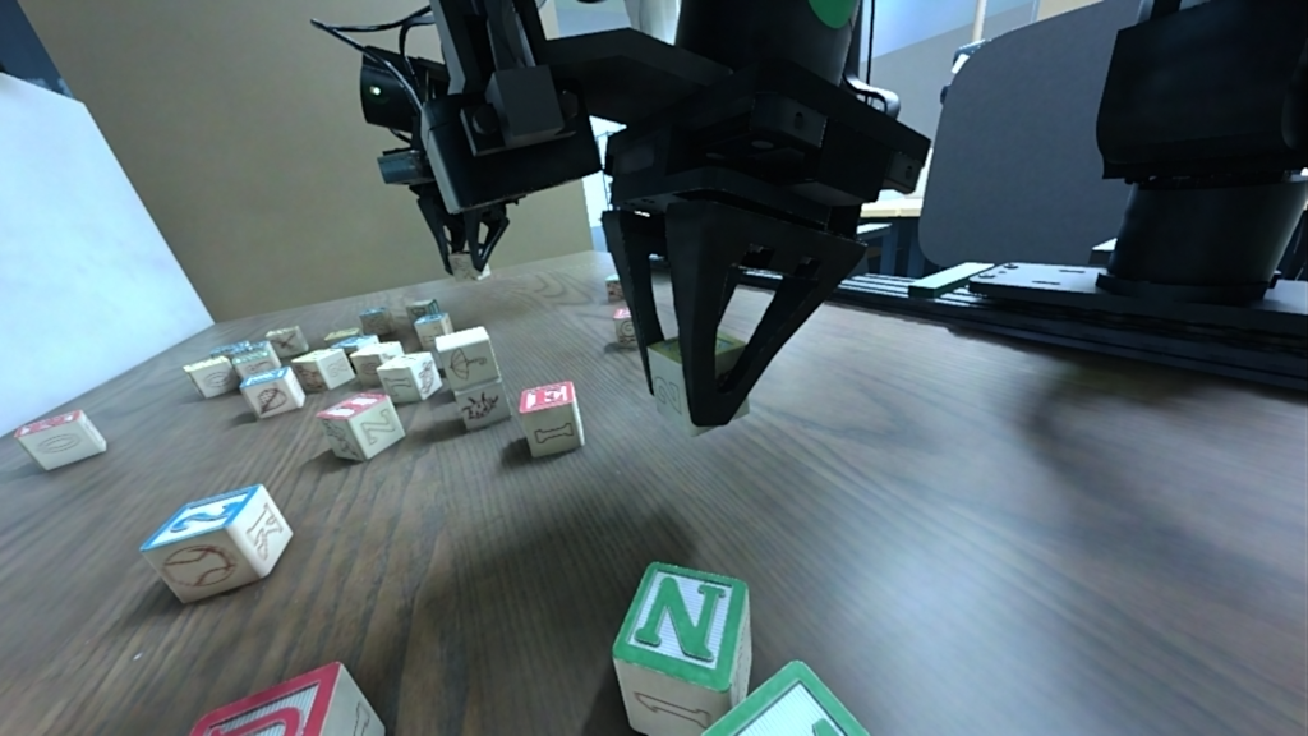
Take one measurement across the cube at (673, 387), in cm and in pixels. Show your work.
Real span ≈ 4.0 cm
Endpoints: (654, 343), (695, 436)
Span in pixels = √((695 - 654)² + (436 - 343)²) = 102 px
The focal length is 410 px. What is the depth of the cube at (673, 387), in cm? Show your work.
Distance from the camera = focal length × real span / span in pixels = 410 × 4.0 / 102 = 16.1 cm
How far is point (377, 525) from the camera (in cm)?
20.1
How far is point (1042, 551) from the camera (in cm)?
14.5
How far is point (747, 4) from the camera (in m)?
0.113
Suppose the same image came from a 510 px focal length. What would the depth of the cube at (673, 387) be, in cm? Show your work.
Distance from the camera = focal length × real span / span in pixels = 510 × 4.0 / 102 = 20.0 cm
